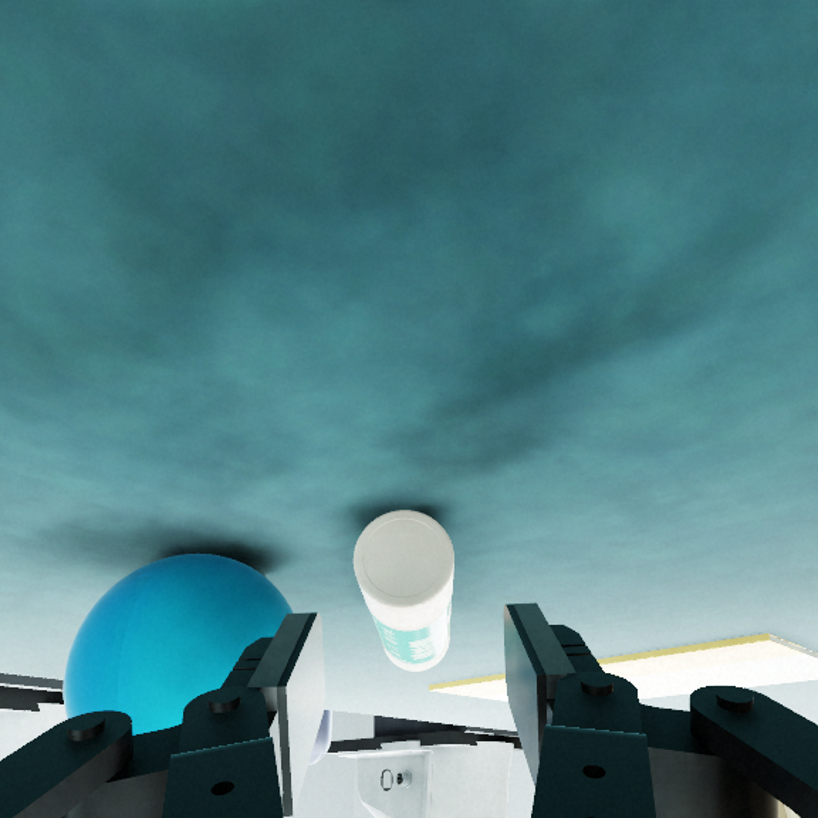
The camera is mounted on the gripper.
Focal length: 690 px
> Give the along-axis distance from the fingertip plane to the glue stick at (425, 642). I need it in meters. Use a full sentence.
Measured along the approach axis, the fingertips are short of the glue stick at (425, 642) by 0.060 m.
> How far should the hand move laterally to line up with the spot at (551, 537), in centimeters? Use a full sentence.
The left-right offset of the spot at (551, 537) with respect to the end effector is 4.0 cm right.
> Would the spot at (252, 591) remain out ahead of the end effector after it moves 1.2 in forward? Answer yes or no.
Yes
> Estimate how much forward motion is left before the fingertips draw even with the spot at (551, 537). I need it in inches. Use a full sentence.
Only counting the approach direction, the spot at (551, 537) is forward of the fingertip plane by 2.2 in.
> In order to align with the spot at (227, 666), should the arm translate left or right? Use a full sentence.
The spot at (227, 666) is positioned to the gripper's left.
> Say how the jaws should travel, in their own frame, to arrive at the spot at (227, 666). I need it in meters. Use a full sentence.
The hand-frame displacement from the fingertips to the spot at (227, 666) is 0.046 m left, 0.013 m down and 0.027 m forward.
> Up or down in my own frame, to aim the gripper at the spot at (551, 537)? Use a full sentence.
To aim directly at the spot at (551, 537), the end effector must shift, in its own frame, up.
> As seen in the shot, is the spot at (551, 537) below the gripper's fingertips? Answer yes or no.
No.
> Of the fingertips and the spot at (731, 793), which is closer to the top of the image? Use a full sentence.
The fingertips are closer to the top edge than the spot at (731, 793).
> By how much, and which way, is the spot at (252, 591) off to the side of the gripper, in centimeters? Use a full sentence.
The side-to-side move that centers the gripper on the spot at (252, 591) is 4.4 cm left.
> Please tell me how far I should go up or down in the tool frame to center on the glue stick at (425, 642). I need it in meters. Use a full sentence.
The gripper's vertical error to the glue stick at (425, 642), expressed in its own frame, is 0.021 m down.
